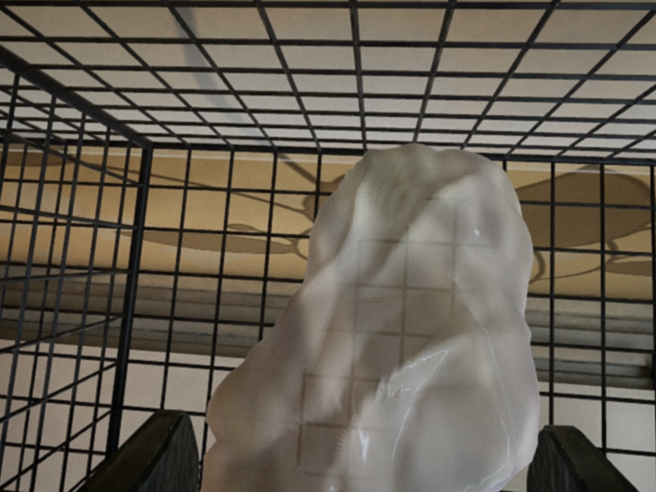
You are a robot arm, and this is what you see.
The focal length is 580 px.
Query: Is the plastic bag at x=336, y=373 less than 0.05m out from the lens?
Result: No.
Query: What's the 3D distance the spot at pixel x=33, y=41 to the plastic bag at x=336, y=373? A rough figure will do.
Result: Approximately 0.06m.
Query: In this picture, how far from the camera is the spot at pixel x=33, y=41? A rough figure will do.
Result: Approximately 0.07m.
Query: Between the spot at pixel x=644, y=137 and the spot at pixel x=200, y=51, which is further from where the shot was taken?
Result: The spot at pixel x=644, y=137.
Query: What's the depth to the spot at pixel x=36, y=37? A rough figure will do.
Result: Approximately 0.07m.
